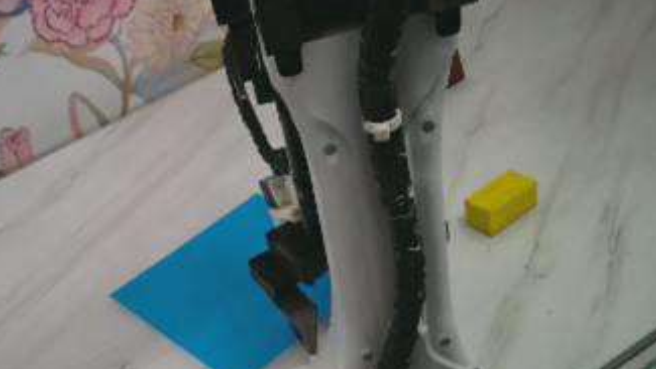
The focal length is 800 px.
Please estimate the real-world length of the yellow box @ [519, 192], taking its longest visible dimension.
(A) 12.9 centimeters
(B) 3.7 centimeters
(C) 24.1 centimeters
(D) 6.9 centimeters
D
How wide should I open the fingers to get around the yellow box @ [519, 192]?
(A) 4.0 centimeters
(B) 8.2 centimeters
A
Find the distance between the yellow box @ [519, 192] and the camera.
(A) 69.1 centimeters
(B) 108.0 centimeters
A
